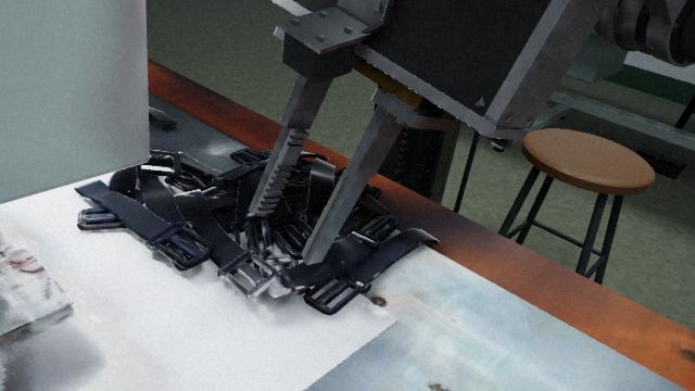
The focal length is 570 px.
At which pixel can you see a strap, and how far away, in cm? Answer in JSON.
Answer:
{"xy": [124, 187], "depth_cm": 42.6}

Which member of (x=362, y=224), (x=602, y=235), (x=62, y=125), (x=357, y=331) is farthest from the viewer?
(x=602, y=235)

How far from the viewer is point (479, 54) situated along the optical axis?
224 millimetres

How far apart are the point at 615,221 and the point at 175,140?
1.333 m

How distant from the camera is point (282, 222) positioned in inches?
15.77

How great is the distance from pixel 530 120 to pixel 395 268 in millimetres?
181

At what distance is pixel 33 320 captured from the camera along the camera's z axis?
11.96 inches

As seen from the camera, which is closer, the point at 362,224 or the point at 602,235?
the point at 362,224

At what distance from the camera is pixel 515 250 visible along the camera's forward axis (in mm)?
457

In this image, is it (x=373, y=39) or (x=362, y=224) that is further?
(x=362, y=224)

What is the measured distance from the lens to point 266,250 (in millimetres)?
371

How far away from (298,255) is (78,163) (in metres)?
0.183

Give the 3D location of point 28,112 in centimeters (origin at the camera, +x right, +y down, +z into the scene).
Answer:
(-10.4, -2.7, 18.7)

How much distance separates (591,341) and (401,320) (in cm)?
12.3

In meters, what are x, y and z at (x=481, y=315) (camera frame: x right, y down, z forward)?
(0.087, 0.078, 0.371)

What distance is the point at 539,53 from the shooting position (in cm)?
21.2

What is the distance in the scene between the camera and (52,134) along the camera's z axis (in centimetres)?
19.7

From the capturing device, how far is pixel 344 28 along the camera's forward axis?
9.53 inches
